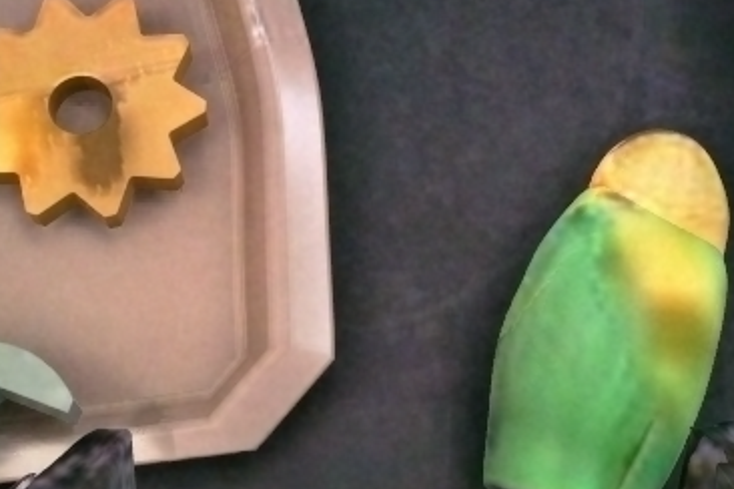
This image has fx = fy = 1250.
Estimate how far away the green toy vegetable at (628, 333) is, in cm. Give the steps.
True size ≈ 4.0 cm
Opposite edges: (515, 296), (713, 362)
Apparent size = √((713 − 515)² + (362 − 296)²) = 209 px
Depth = focal length × true size ÷ apparent size = 1250 × 4.0 ÷ 209 = 23.9 cm
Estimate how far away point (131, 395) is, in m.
0.261
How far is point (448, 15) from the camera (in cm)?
28.7
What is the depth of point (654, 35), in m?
0.287
